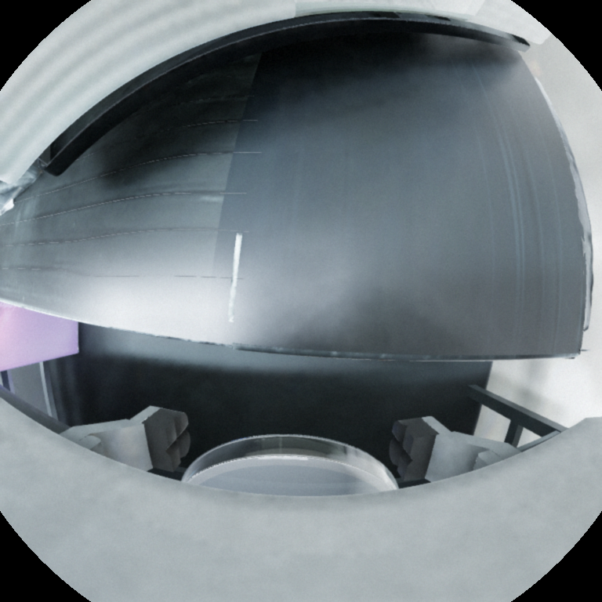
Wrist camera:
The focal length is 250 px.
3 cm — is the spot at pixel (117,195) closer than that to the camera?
no
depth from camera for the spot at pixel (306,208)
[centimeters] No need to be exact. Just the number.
8
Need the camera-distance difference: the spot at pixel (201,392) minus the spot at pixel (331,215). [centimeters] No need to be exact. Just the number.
15
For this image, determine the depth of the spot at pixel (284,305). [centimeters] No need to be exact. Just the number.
8
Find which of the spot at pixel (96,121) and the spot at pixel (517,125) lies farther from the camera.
spot at pixel (517,125)
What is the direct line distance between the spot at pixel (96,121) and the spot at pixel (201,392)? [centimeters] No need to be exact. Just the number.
24
